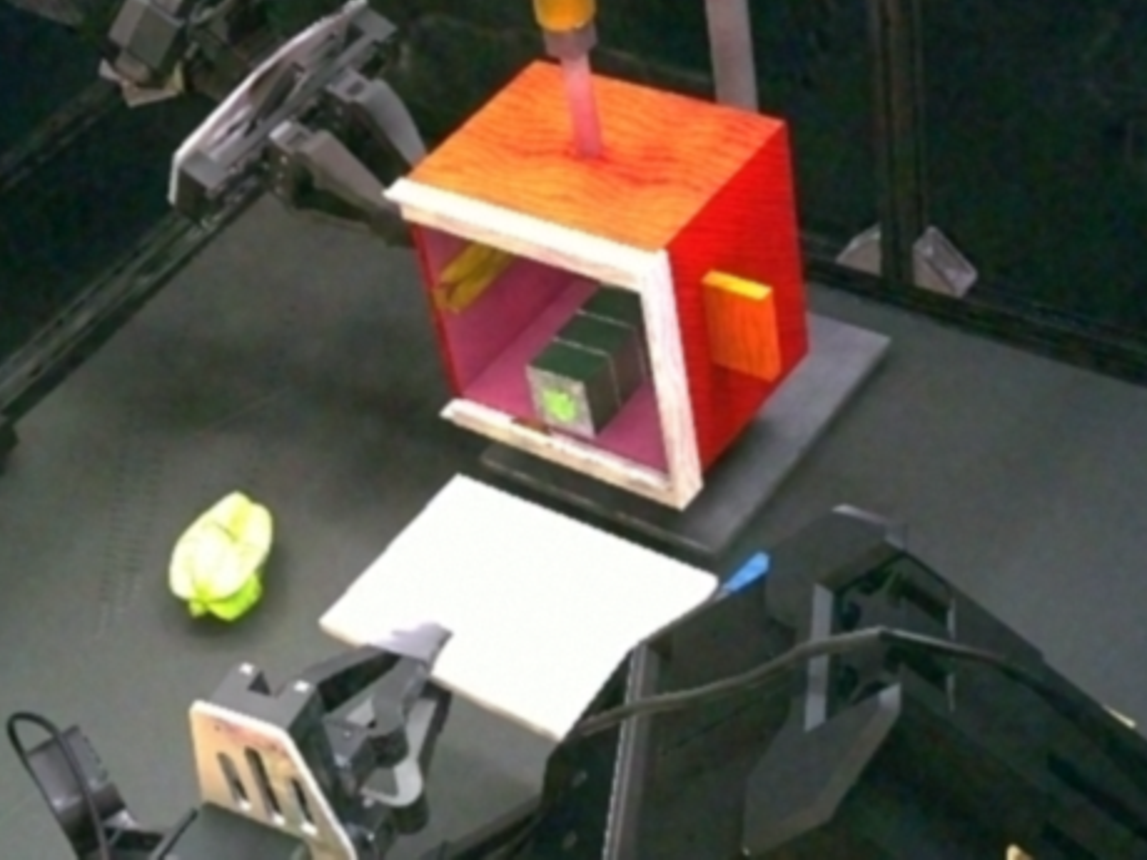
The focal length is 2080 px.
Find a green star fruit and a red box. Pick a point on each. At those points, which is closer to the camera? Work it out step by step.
Green star fruit: at (225, 562), depth: about 106.0 cm
Red box: at (744, 365), depth: about 95.2 cm
Comparison: 95.2 < 106.0
Answer: red box
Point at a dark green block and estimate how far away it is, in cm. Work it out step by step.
Pixel: (607, 332)
Edges: (573, 314), (642, 386)
Size in the image = sqrt((642 - 573)^2 + (386 - 314)^2) = 100 px
Real size: about 4.9 cm
Distance = focal length * real size / size in the image = 2080 * 4.9 / 100 = 101.9 cm
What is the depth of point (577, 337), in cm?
102.2
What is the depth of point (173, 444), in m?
1.19
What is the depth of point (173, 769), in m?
1.01
